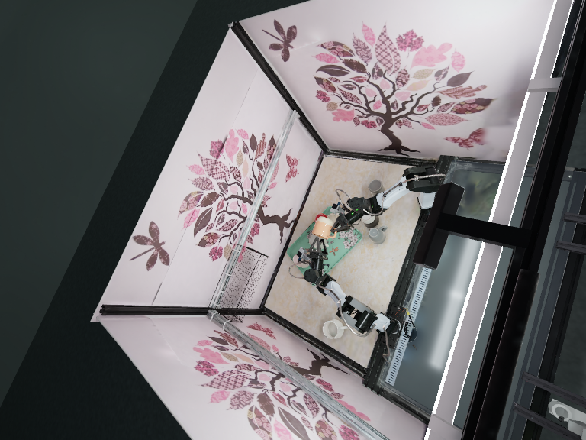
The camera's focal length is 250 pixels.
| the point at (342, 422) distance to camera | 867 mm |
| nearer item, the point at (486, 283) vs the point at (445, 75) | The point at (486, 283) |
| depth difference (the point at (268, 299) farther than the point at (387, 57)) | 733 mm |
